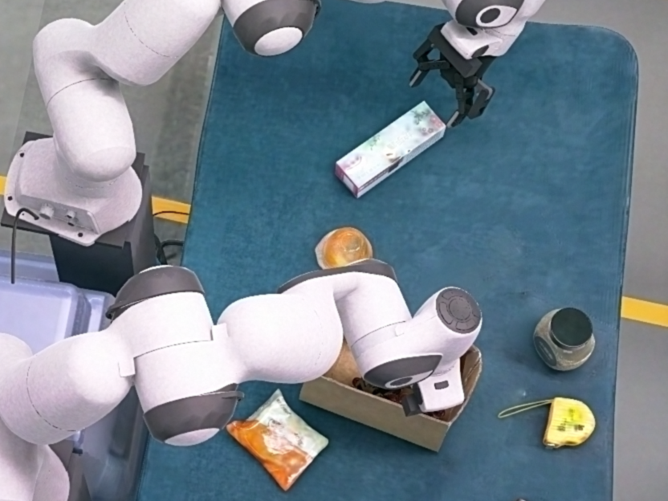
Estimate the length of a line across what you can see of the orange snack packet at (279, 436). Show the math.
Physical size ≈ 11.5 cm
Opposite edges: (255, 411), (307, 466)
Size in pixels = √((307 - 255)² + (466 - 411)²) = 76 px
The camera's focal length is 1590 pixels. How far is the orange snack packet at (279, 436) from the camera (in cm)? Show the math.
Distance = focal length × physical size / size in pixels = 1590 × 11.5 / 76 = 240.6 cm
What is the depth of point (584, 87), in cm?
271.9
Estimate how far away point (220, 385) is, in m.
1.876
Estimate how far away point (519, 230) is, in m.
2.610
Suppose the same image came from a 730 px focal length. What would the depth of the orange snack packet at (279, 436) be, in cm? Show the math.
Distance = focal length × physical size / size in pixels = 730 × 11.5 / 76 = 110.5 cm
